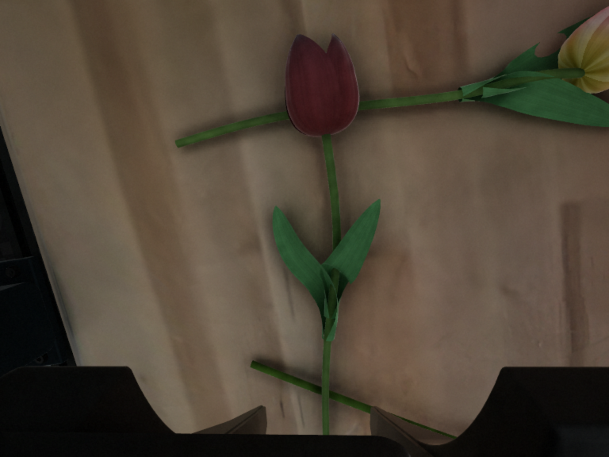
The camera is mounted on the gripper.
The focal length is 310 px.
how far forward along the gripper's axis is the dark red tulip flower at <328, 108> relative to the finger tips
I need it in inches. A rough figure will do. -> 2
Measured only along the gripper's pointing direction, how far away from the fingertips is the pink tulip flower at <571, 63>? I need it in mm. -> 71
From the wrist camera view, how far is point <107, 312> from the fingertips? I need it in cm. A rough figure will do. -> 15
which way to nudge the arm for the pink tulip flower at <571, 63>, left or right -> right
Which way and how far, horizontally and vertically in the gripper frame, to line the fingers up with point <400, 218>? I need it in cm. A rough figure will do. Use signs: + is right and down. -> [5, -7]
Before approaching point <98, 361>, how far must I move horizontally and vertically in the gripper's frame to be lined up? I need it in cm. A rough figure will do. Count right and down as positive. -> [-15, 3]
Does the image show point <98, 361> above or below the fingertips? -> above
